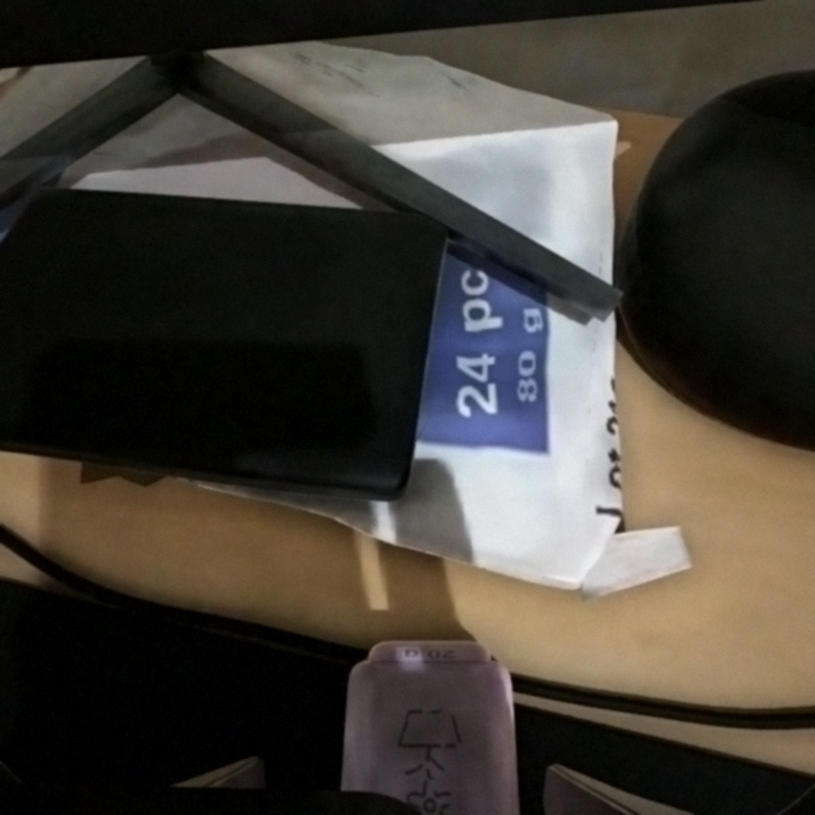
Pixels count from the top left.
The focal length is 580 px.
<question>The black cable near (217,622): still ahead of the fingertips after they advance 2.7 centimetres in the direction they face? Write 1 for yes and 0 for no.</question>
<answer>1</answer>
<question>Looking at this photo, what's the depth of the spot at pixel (86,328)? (in cm) Use a full sentence.</question>
<answer>The z-distance from the camera to the spot at pixel (86,328) is 19.5 centimetres.</answer>
<question>How far does the spot at pixel (683,359) lie from the point of view of this shot? (in cm) Use a full sentence.</question>
<answer>From where the picture was taken, the spot at pixel (683,359) is about 22.6 centimetres away.</answer>
<question>Should the TCP slide left or right to align with the black cable near (217,622)? Use a full sentence.</question>
<answer>To reach the black cable near (217,622), the hand has to go left.</answer>
<question>Is the spot at pixel (518,352) inside 9 centimetres of the manipulator's finger tips? Write 1 for yes and 0 for no.</question>
<answer>0</answer>
